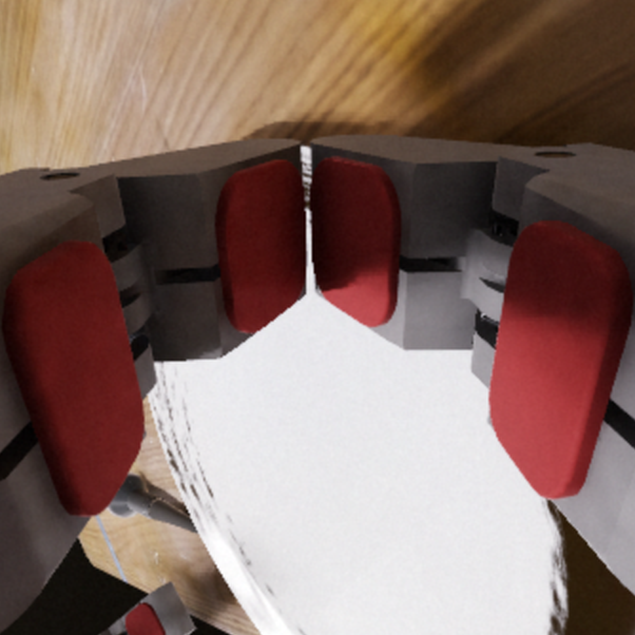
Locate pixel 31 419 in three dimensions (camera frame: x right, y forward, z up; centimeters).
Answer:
(-2.9, 5.4, -1.1)

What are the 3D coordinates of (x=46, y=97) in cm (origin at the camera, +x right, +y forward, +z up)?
(-16.1, 33.8, 12.7)

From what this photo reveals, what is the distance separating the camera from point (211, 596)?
1.261 ft

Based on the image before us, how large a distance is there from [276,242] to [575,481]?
0.073 m

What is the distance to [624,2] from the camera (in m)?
0.107

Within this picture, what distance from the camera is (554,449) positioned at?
0.061 m

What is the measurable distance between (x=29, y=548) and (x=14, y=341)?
0.022 meters

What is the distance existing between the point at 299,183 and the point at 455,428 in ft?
0.278

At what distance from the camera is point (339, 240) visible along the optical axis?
114 millimetres

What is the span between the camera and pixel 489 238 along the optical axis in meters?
0.091

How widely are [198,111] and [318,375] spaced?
0.366 feet

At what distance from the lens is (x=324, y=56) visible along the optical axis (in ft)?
0.538

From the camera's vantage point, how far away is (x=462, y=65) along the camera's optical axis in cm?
13.3

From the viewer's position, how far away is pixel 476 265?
3.83 inches

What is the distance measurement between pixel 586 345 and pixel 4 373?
0.185ft

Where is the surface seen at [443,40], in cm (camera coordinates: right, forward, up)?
(2.9, 13.5, 6.2)

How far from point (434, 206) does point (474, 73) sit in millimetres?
53

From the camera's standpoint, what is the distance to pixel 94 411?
0.062 metres
